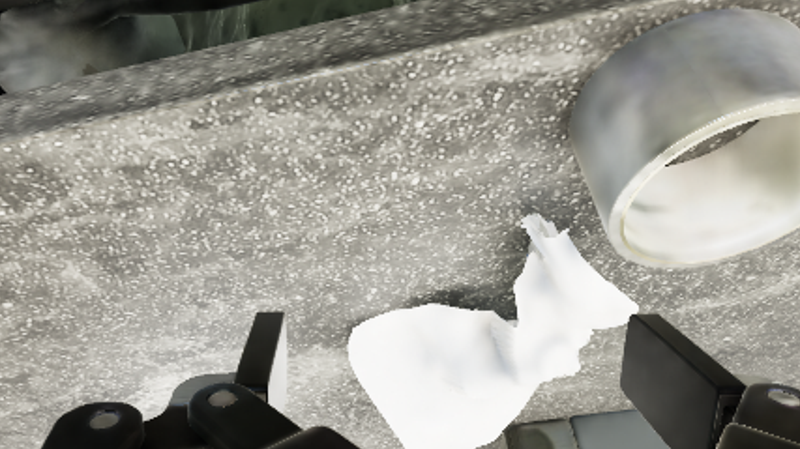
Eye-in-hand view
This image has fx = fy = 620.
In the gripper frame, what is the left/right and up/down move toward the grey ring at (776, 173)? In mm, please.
Go 143 millimeters to the right and 25 millimeters up.
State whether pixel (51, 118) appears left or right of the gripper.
Left!
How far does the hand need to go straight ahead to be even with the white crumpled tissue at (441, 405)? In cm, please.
Approx. 15.5 centimeters.
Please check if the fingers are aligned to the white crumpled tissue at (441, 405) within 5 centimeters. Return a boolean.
false
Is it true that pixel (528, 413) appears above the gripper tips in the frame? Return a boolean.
False.
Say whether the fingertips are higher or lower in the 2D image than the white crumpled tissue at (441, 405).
The fingertips are higher in the 2D image.
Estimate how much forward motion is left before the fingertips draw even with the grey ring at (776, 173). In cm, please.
I'd say 8.2 centimeters.
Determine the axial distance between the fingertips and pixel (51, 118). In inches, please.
Roughly 3.6 inches.
